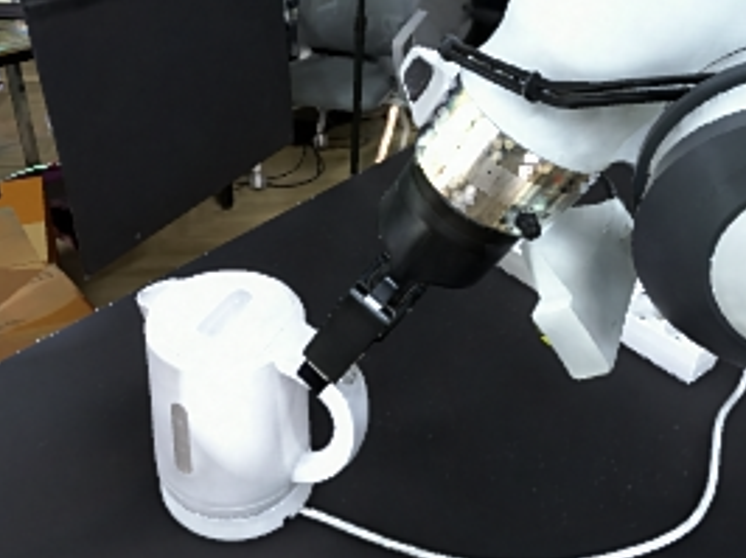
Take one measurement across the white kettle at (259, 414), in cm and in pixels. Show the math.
Real size ~ 18.8 cm
Endpoints: (244, 272), (270, 506)
Size in pixels = sqrt((270 - 244)**2 + (506 - 272)**2) = 235 px
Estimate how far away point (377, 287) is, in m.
0.378
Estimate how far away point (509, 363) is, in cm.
72.4
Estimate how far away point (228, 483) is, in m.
0.520
